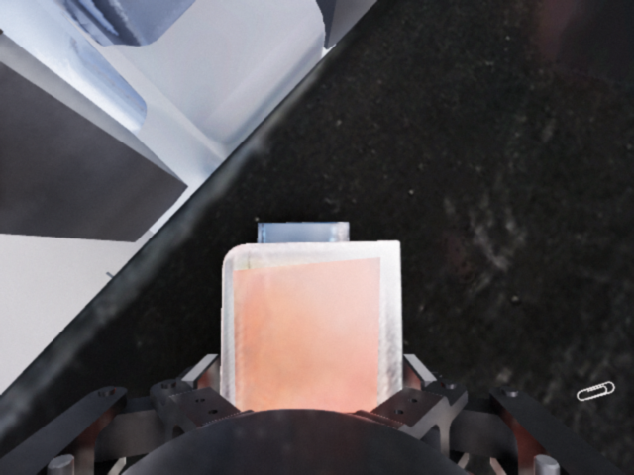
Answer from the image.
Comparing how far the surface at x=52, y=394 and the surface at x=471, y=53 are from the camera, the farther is the surface at x=471, y=53.
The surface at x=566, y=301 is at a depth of 23.3 cm.
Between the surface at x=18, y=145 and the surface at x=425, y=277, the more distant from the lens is the surface at x=18, y=145.
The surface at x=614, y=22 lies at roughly 24.6 cm from the camera.
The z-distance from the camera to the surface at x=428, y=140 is 23.0 cm.
